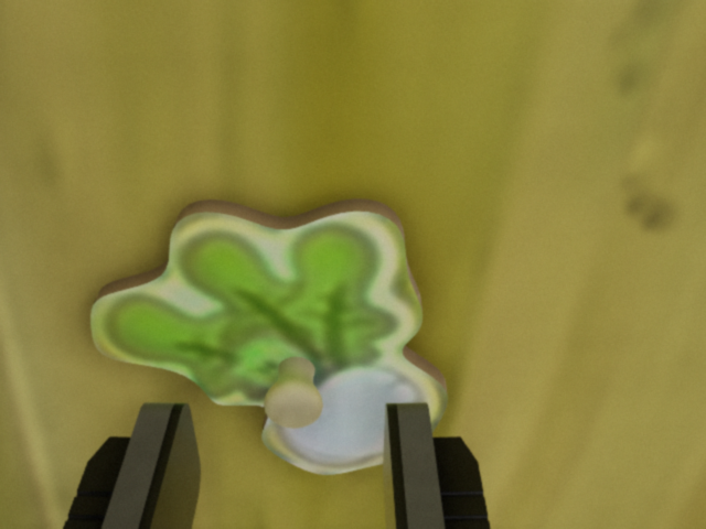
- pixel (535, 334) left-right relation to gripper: right
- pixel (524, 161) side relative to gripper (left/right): right
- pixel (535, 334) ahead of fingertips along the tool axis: 3.0 centimeters
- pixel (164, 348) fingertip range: 3.6 centimeters
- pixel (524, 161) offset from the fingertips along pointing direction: 3.0 centimeters
